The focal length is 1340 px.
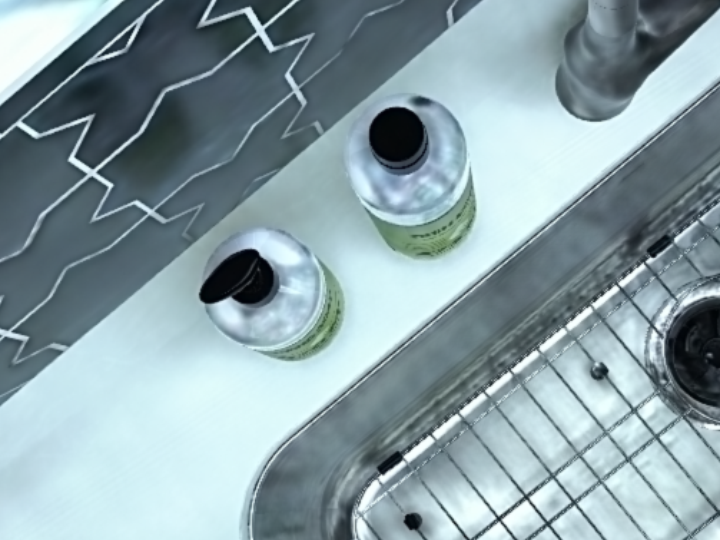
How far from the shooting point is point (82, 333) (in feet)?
2.806

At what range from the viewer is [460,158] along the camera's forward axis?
2.222ft

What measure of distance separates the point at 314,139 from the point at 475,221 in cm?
11.6

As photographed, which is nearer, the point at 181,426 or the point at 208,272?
the point at 208,272

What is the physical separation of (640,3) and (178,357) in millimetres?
355

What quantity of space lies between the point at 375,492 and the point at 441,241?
349 mm

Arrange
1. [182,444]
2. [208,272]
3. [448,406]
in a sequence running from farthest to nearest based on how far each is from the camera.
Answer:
[448,406], [182,444], [208,272]

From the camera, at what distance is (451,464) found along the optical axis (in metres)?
1.063

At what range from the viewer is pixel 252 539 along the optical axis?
854mm

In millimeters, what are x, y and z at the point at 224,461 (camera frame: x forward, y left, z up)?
(841, 86, -121)

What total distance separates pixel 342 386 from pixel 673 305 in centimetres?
34.9

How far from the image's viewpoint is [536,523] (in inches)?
41.36

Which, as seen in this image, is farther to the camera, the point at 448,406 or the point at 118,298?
the point at 448,406

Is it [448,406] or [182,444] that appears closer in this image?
[182,444]

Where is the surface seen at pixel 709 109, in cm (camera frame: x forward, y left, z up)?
(89.1, -23.0, 10.5)

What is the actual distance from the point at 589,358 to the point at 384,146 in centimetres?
47.3

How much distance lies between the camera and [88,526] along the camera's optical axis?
0.845m

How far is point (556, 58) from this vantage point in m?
0.853

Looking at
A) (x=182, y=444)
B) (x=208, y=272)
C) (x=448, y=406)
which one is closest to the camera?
(x=208, y=272)

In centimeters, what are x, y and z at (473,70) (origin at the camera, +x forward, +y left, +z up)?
(85.8, -7.2, 12.6)

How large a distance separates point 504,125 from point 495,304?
0.147 m

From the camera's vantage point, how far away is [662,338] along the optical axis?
1.034 m

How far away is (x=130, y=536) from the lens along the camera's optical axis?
841mm
